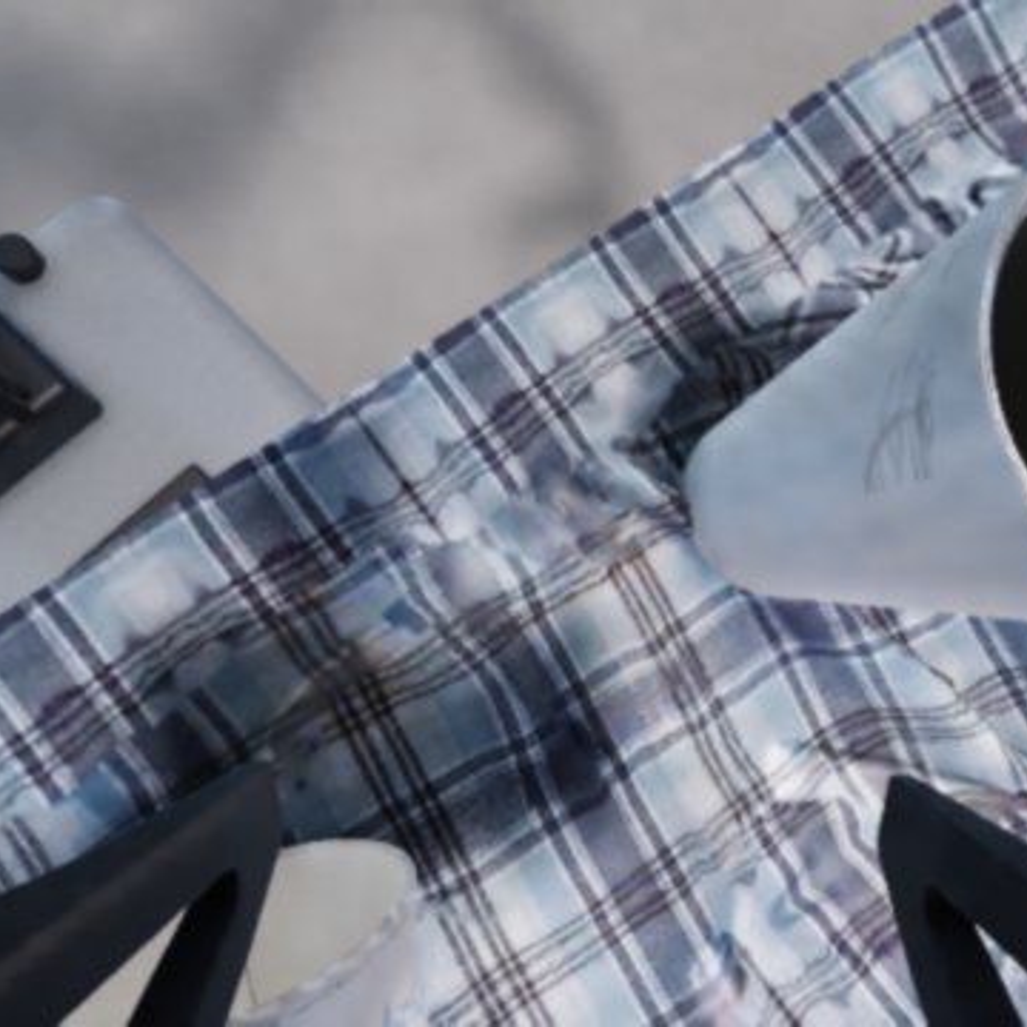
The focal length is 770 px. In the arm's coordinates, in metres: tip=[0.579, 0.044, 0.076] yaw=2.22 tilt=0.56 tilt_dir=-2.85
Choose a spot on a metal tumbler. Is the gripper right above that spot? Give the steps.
Metal tumbler: at (985, 435)
Where the gripper would land: (481, 696)
Offset right in the picture ≈ 0.058 m
Offset up in the picture ≈ 0.055 m
Picture right, in the arm's axes = (cos(yaw), sin(yaw)) = (cos(2.22), sin(2.22)) = (-0.605, 0.797)
Picture up, in the arm's axes = (-sin(yaw), cos(yaw)) = (-0.797, -0.605)
Move = offset right × picture right + offset up × picture up = 0.058 × (-0.605, 0.797) + 0.055 × (-0.797, -0.605) = (-0.079, 0.013) m
Goal = tip + move = (0.579, 0.044) + (-0.079, 0.013) = (0.500, 0.057) m
Length of the move = √((-0.079)² + 0.013²) = 0.080 m
Lined up (within 0.02 m)? 0.080 ≥ 0.02, so no
